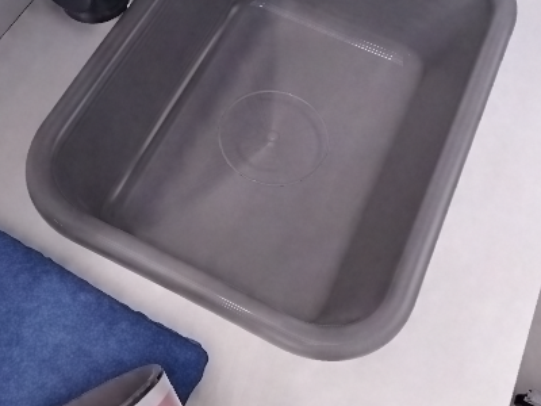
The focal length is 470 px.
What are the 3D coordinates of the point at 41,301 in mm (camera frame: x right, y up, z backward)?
(-85, -36, -161)

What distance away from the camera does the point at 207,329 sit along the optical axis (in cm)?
18.3

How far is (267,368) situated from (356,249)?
9.4cm

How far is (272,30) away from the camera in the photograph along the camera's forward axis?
332 millimetres

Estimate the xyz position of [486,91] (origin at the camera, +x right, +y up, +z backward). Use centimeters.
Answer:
(9.9, 5.1, -24.5)

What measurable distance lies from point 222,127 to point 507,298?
0.175 m

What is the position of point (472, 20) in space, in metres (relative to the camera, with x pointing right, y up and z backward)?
(0.108, 0.099, -0.288)

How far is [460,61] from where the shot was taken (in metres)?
0.275

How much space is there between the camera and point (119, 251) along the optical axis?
183mm

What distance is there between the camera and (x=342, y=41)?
33.5cm

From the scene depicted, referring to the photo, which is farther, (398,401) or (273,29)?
(273,29)

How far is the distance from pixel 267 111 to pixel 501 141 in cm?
12.9

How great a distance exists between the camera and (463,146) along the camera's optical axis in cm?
22.9

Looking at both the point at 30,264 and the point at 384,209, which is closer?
the point at 30,264

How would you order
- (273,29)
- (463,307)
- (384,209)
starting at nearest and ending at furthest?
(463,307)
(384,209)
(273,29)

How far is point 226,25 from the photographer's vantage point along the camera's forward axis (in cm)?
32.5

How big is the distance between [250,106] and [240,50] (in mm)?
44

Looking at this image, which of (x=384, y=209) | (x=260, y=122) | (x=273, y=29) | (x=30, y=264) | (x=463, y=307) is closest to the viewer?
(x=30, y=264)

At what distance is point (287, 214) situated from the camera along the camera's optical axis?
0.276 m

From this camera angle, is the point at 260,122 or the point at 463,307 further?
the point at 260,122

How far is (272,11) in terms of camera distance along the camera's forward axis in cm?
33.7

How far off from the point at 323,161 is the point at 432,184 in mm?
86

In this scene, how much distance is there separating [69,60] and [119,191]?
0.242 feet
